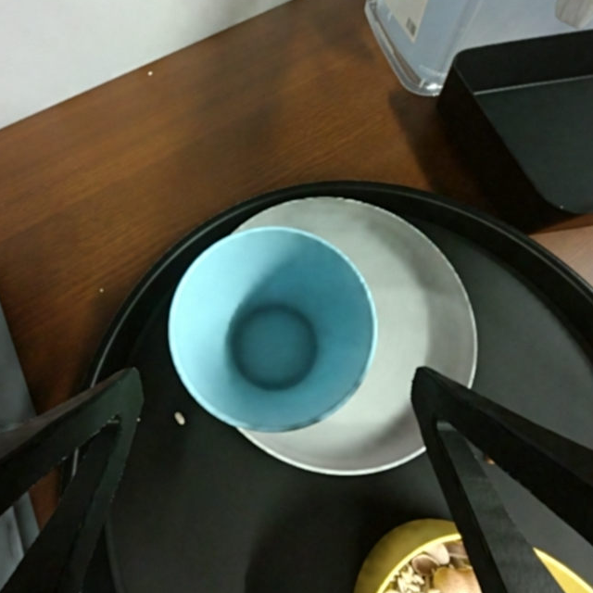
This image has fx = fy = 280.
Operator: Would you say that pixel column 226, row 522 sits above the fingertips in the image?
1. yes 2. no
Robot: 2. no
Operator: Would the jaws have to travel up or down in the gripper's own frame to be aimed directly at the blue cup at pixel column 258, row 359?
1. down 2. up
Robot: 1. down
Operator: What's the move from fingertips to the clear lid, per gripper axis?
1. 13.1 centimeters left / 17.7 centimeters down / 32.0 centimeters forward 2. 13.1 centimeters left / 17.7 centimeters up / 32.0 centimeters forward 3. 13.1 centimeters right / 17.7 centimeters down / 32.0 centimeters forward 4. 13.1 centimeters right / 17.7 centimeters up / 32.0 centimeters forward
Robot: 4. 13.1 centimeters right / 17.7 centimeters up / 32.0 centimeters forward
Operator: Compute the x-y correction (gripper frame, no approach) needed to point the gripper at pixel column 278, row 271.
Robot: 0.2 centimeters right / 1.4 centimeters up
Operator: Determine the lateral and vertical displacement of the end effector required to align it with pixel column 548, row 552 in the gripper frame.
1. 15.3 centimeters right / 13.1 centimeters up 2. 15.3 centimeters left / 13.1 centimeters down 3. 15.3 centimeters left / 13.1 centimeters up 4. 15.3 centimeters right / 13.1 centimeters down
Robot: 4. 15.3 centimeters right / 13.1 centimeters down
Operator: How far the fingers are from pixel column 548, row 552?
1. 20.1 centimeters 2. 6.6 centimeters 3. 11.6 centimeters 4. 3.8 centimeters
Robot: 1. 20.1 centimeters
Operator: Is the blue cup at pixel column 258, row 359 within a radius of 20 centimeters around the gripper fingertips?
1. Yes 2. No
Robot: 1. Yes
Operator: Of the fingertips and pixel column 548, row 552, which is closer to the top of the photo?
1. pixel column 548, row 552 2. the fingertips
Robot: 2. the fingertips
